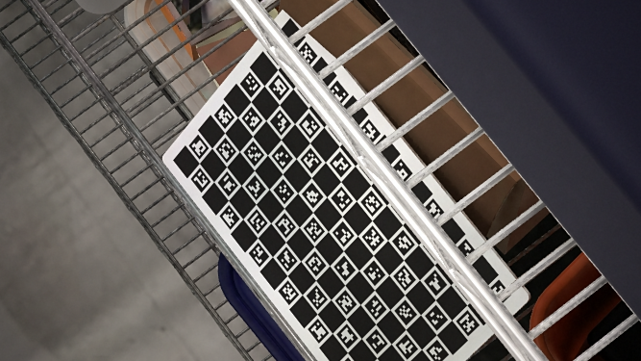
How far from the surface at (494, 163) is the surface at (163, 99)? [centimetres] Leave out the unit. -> 103
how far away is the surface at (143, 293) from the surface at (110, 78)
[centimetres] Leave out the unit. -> 27
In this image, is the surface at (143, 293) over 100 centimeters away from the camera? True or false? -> True.
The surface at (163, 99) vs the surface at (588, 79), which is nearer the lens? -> surface at (588, 79)
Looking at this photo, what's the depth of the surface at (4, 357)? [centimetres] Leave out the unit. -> 237
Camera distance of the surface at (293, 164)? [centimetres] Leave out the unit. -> 160
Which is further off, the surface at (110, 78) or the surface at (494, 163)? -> surface at (110, 78)
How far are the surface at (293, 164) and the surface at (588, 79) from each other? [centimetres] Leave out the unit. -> 91
